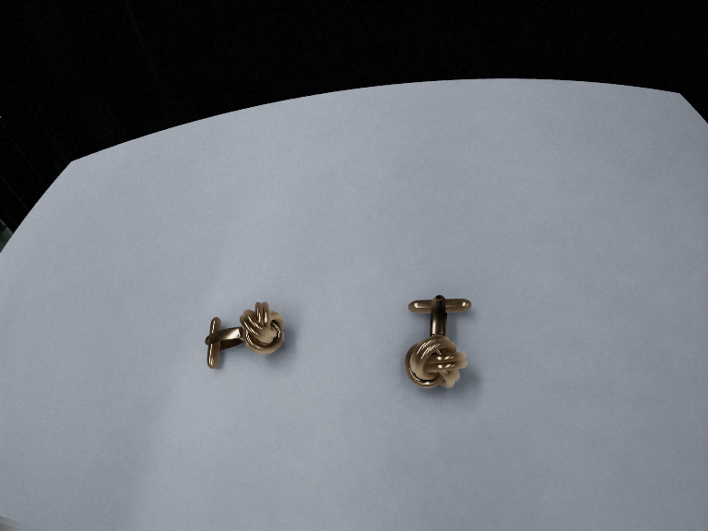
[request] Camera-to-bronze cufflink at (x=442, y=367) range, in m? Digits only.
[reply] 0.077
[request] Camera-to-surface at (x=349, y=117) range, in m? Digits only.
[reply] 0.180
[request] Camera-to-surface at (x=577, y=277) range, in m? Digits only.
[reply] 0.095
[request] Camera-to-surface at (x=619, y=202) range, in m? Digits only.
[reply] 0.108
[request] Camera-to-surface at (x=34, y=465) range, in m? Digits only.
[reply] 0.088
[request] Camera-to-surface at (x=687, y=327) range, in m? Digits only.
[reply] 0.075
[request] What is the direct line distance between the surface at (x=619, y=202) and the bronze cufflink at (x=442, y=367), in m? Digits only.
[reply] 0.095
